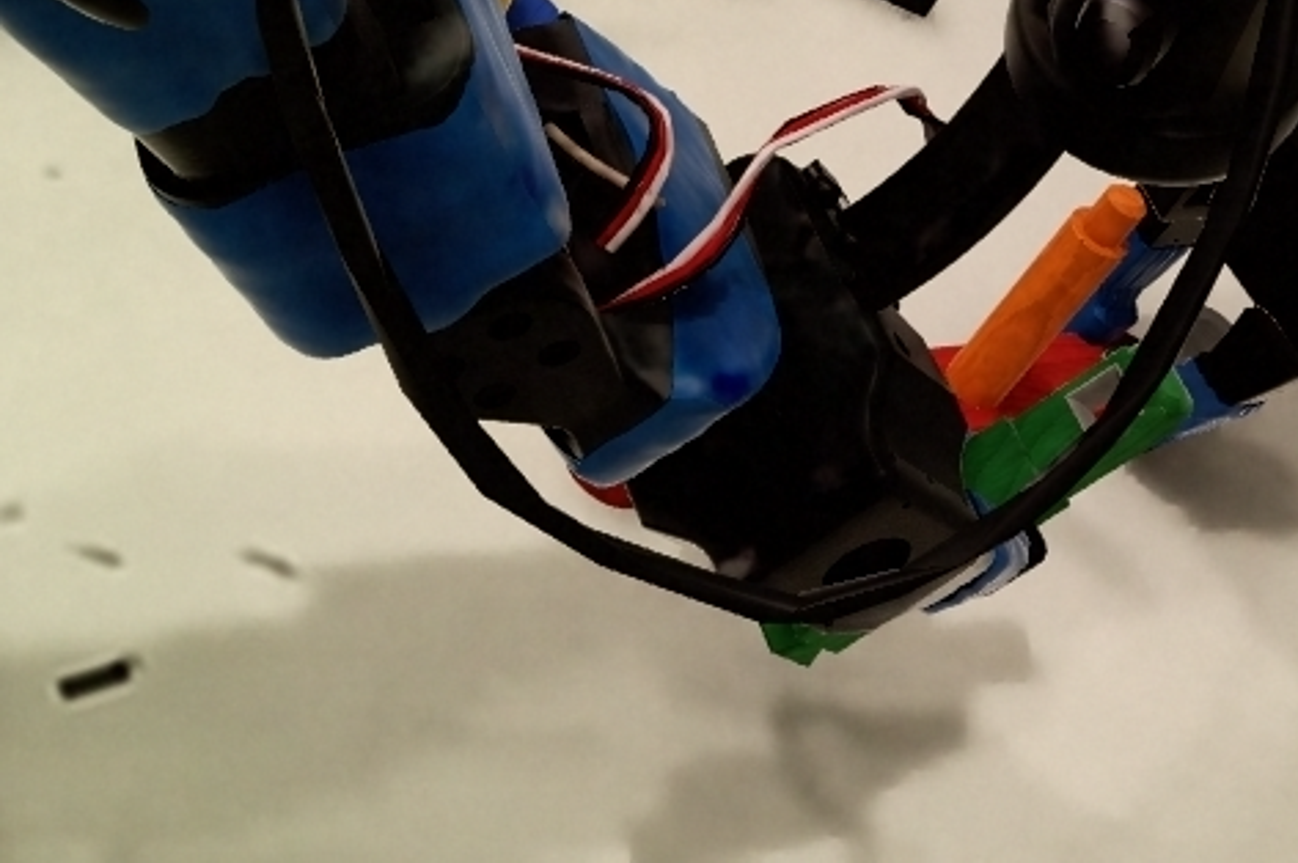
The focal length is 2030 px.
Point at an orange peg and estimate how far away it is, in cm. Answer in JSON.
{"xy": [1054, 270], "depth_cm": 44.8}
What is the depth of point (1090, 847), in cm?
42.9
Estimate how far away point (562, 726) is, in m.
0.38
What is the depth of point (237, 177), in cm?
19.9
